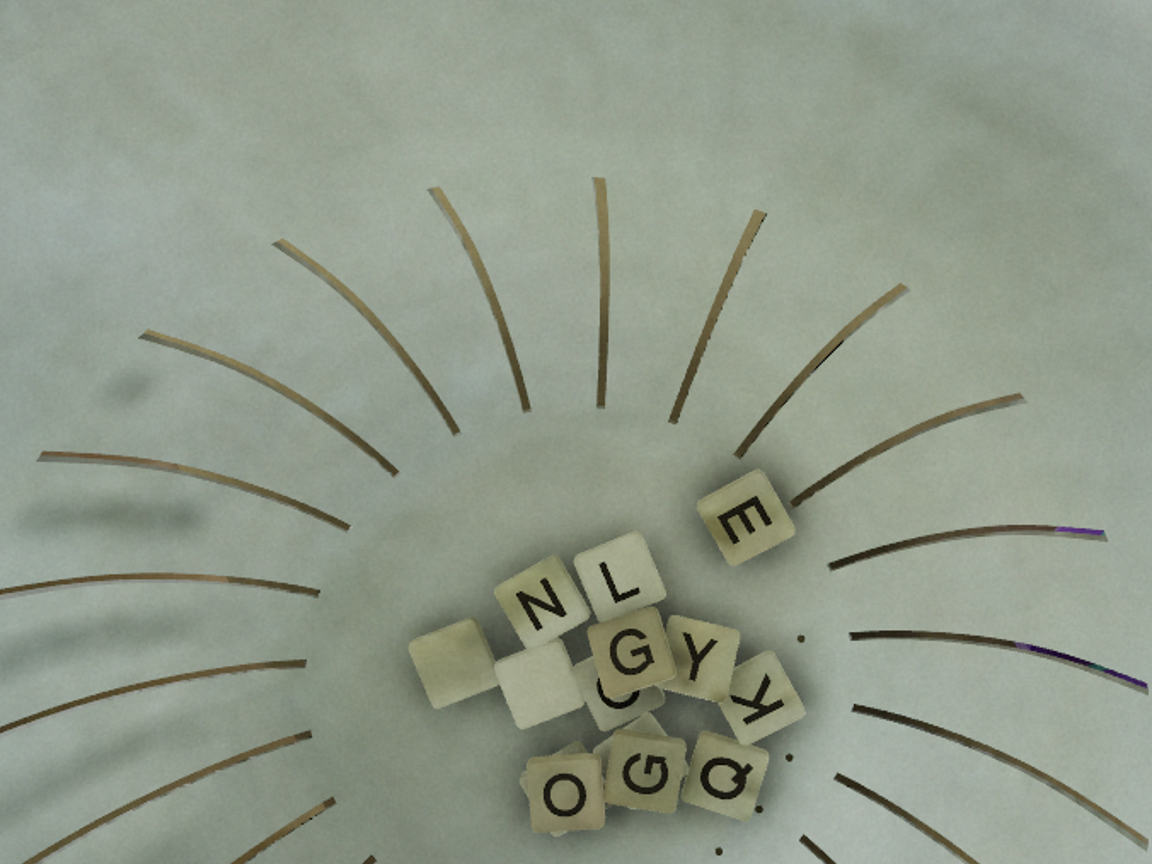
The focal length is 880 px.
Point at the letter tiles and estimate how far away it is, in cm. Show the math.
Position in the image: (759, 518)
Opposite edges: (712, 536), (779, 499)
Apparent size = √((779 - 712)² + (536 - 499)²) = 77 px
True size ≈ 1.9 cm
Depth = focal length · true size / apparent size = 880 · 1.9 / 77 = 21.7 cm
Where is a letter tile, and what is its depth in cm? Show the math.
Position in the image: (568, 786)
Opposite edges: (563, 755), (568, 831)
Apparent size = √((568 - 563)² + (831 - 755)²) = 76 px
True size ≈ 2.0 cm
Depth = focal length · true size / apparent size = 880 · 2.0 / 76 = 23.2 cm
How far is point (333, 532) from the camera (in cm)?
22.2
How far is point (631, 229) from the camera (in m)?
0.169
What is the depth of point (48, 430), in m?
0.148
